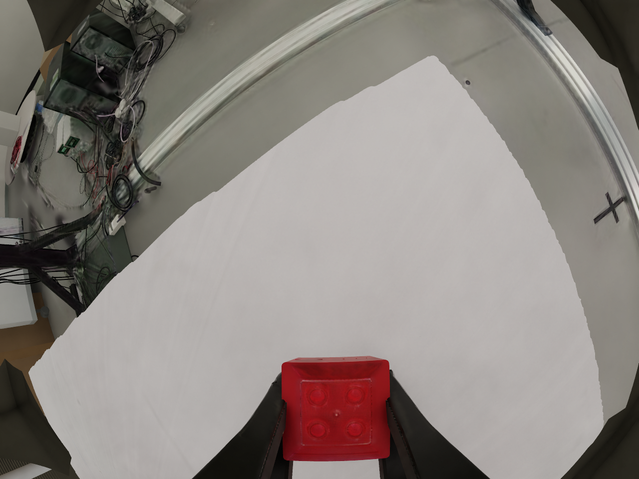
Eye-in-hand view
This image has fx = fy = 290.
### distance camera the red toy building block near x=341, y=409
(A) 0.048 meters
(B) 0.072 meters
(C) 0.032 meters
B

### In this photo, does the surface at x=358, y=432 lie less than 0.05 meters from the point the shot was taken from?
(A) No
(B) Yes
A

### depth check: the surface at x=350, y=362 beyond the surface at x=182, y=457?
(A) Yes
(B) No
B

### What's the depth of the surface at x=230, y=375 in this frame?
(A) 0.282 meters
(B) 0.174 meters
B

